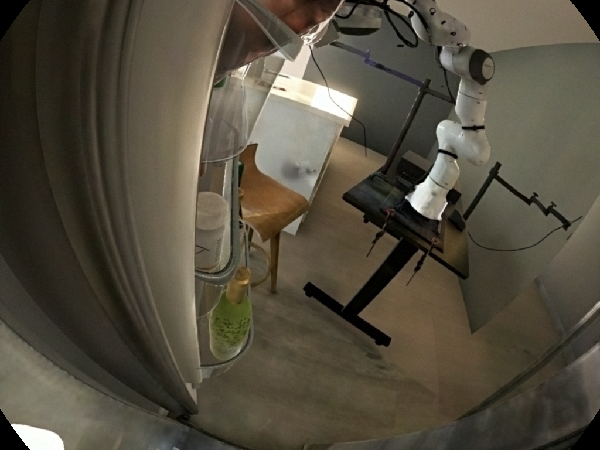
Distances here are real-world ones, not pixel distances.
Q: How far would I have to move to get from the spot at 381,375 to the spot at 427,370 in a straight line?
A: About 36.2 cm
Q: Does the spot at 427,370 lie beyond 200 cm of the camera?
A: Nope
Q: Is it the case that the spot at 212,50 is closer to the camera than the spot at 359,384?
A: Yep
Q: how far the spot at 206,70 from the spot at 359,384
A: About 134.8 cm
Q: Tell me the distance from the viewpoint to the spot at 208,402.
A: About 78.2 cm
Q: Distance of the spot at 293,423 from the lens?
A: About 81.0 cm
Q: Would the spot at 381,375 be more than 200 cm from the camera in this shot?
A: Nope
